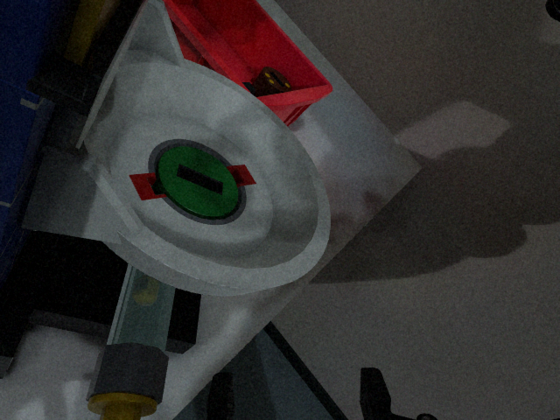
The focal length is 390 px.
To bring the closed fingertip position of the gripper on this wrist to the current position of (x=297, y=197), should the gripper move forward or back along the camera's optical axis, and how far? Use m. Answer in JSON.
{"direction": "forward", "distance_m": 0.054}

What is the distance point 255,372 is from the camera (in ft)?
3.295

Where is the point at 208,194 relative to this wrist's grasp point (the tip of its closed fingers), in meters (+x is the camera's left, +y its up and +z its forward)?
(0.043, 0.085, 0.031)

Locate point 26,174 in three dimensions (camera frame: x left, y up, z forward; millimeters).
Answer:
(69, 10, 105)

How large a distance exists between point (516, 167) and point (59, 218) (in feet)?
2.326

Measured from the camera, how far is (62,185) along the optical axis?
0.368 ft

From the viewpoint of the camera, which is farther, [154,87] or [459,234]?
[459,234]

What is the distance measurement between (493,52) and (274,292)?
55.1 centimetres

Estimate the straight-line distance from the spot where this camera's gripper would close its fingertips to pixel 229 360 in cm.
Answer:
12.1

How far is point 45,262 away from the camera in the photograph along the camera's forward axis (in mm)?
203

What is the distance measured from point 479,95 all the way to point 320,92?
1.146 feet

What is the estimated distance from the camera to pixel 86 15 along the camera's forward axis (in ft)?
0.238

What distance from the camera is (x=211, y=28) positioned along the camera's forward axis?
534mm

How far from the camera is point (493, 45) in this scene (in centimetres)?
61.3

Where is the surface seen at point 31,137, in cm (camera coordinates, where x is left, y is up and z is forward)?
(5.6, 1.6, 8.7)

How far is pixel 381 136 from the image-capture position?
69.7cm

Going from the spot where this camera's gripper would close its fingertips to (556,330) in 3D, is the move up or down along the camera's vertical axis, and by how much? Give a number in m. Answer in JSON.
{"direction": "down", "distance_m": 0.141}

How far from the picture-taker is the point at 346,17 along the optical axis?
28.19 inches

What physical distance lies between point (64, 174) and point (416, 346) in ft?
2.936

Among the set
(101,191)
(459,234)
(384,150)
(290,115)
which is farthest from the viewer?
(459,234)

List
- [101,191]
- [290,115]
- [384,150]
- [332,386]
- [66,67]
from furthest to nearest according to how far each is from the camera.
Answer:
[332,386]
[384,150]
[290,115]
[101,191]
[66,67]

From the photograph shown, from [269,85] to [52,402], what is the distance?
1.230ft

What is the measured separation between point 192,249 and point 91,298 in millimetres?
93

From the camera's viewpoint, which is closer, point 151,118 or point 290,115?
point 151,118

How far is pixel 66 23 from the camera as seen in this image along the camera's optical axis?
74 mm

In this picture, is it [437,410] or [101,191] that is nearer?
[101,191]

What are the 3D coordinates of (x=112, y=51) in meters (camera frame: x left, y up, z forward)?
(0.035, 0.033, 0.081)
